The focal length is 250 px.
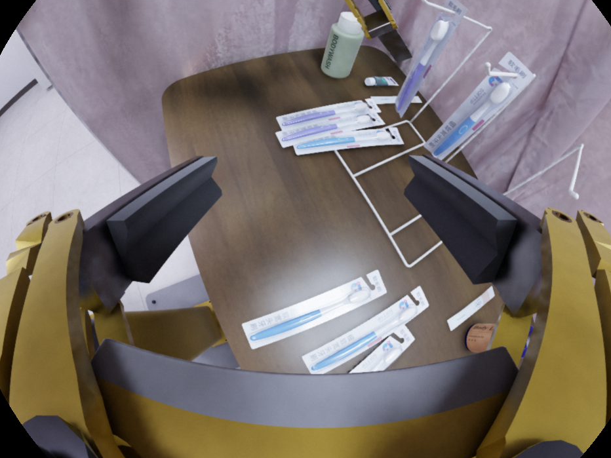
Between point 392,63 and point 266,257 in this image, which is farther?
point 392,63

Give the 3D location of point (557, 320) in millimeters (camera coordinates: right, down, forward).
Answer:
(25, 10, 14)

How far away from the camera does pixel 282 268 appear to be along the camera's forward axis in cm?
36.0

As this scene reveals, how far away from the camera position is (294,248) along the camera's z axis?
0.37 metres

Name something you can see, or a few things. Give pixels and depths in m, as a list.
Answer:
- blue toothbrush packet [478, 106]: 0.231 m
- green bottle [332, 60]: 0.439 m
- white wire rack [379, 220]: 0.396 m

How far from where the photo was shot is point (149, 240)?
2.53 inches

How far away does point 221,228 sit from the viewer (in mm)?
364

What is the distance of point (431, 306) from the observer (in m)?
0.37

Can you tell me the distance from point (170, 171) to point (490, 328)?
472mm

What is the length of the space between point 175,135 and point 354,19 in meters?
0.41

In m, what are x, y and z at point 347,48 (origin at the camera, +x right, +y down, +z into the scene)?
(0.083, -0.367, 0.400)

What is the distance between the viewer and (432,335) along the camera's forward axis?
356 millimetres

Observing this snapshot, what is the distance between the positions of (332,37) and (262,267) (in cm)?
46.1

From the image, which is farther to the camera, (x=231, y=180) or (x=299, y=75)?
(x=299, y=75)

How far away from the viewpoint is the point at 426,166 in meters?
0.09

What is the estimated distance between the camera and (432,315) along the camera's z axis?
1.202ft

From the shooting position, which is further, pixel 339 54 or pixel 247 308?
pixel 339 54

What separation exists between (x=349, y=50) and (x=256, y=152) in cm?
29.2
